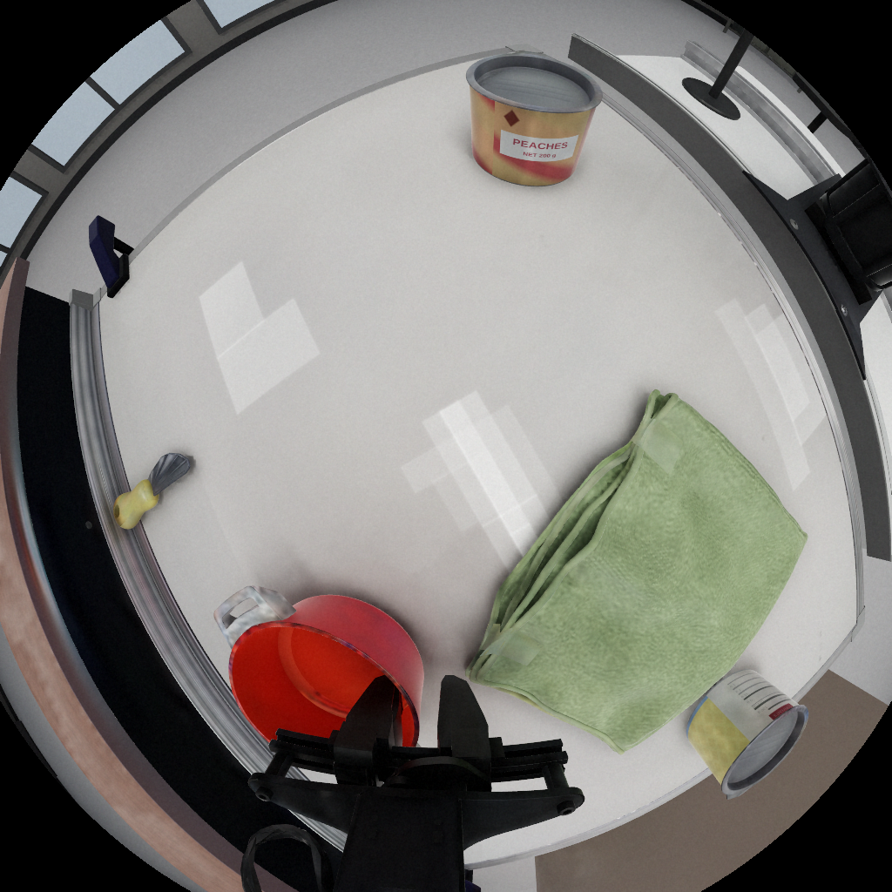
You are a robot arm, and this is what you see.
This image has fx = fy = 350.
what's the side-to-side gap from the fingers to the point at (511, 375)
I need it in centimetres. Right 4.0 centimetres
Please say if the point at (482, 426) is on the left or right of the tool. Right
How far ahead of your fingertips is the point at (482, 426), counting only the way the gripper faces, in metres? 0.027 metres
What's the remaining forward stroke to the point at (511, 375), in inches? 1.0 inches
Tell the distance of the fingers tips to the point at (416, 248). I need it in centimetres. 21.0 centimetres
